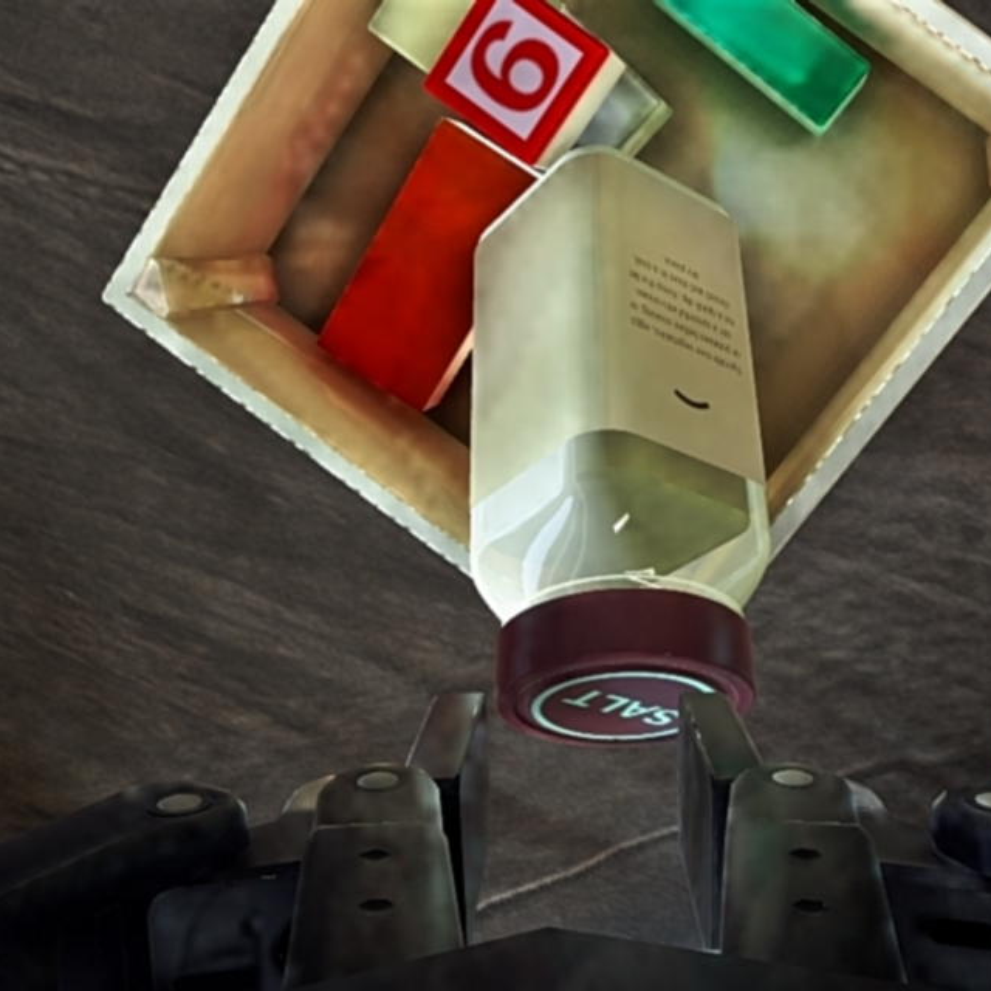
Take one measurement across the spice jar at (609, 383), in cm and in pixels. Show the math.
True size ≈ 5.3 cm
Opposite edges: (472, 388), (753, 379)
Size in the image = √((753 − 472)² + (388 − 379)²) = 281 px
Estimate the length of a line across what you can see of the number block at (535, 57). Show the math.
True size ≈ 2.5 cm
Opposite edges: (482, 131), (566, 15)
Size in the image = √((566 − 482)² + (131 − 15)²) = 143 px
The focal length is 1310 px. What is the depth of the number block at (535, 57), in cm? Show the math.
Distance = focal length × true size / size in the image = 1310 × 2.5 / 143 = 22.9 cm
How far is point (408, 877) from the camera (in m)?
0.10
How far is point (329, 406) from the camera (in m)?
0.27
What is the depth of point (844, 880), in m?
0.10
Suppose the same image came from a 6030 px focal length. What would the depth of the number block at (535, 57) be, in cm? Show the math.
Distance = focal length × true size / size in the image = 6030 × 2.5 / 143 = 105.4 cm
